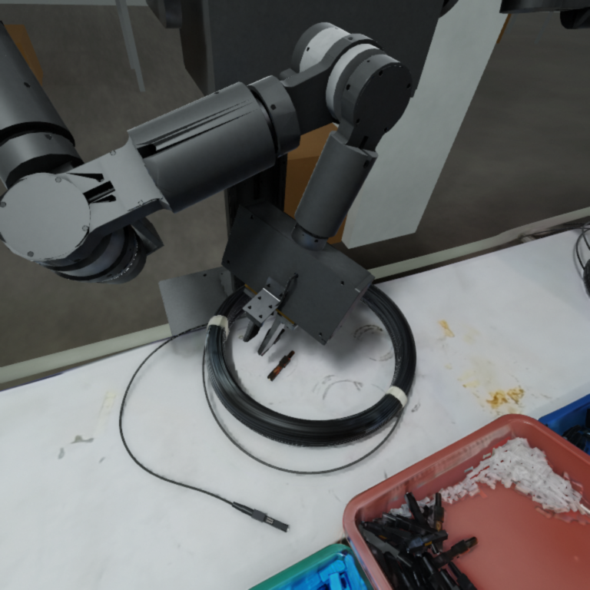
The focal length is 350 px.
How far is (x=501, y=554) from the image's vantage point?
34.2 cm

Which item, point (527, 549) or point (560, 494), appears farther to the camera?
point (560, 494)

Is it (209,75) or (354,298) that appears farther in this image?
(209,75)

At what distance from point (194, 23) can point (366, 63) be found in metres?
0.249

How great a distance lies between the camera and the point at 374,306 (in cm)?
55.1

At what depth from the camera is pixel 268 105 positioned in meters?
0.259

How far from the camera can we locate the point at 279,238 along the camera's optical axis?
35.7 centimetres

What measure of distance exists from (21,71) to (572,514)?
678mm

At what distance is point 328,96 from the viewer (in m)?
0.287

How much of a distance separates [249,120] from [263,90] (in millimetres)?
29

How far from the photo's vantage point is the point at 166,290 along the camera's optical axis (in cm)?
109.5

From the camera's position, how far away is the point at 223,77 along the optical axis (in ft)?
1.241

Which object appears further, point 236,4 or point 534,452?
point 534,452

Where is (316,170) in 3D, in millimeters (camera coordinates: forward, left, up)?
(313, -19, 112)

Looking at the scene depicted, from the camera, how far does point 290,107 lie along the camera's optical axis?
0.866ft

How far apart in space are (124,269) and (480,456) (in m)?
0.444

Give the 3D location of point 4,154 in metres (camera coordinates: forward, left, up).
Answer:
(0.283, 0.235, 0.114)

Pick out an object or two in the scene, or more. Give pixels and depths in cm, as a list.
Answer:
- black cable coil (347, 434): 39.8 cm
- black connector (266, 519): 36.1 cm
